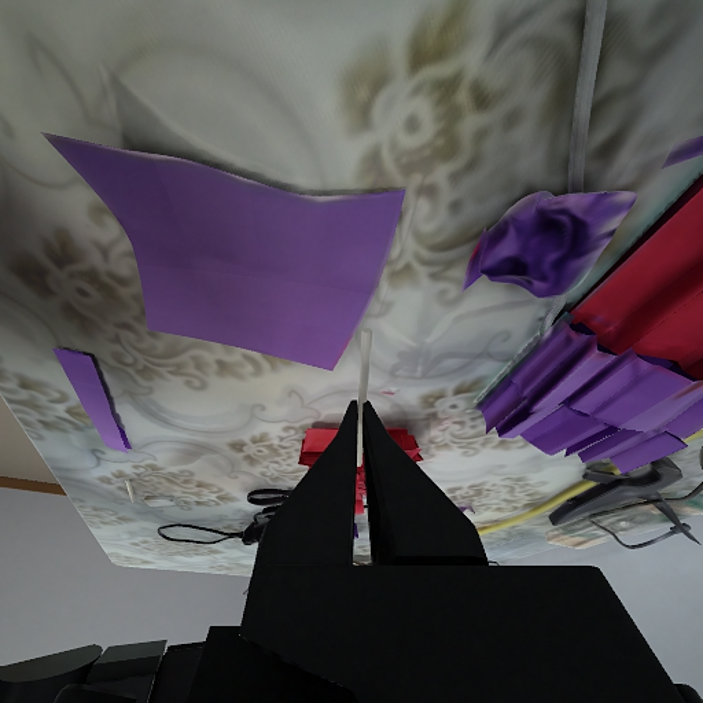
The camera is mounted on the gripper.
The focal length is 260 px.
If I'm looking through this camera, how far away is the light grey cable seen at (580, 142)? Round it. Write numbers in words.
five inches

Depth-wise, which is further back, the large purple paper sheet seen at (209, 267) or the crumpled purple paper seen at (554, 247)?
the large purple paper sheet

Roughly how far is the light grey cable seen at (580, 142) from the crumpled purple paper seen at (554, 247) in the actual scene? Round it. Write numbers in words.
two inches

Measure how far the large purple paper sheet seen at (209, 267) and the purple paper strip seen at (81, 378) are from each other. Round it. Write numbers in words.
seven inches

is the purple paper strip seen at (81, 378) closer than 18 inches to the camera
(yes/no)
yes

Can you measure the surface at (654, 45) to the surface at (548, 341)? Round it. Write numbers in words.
six inches

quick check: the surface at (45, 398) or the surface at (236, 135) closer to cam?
the surface at (236, 135)

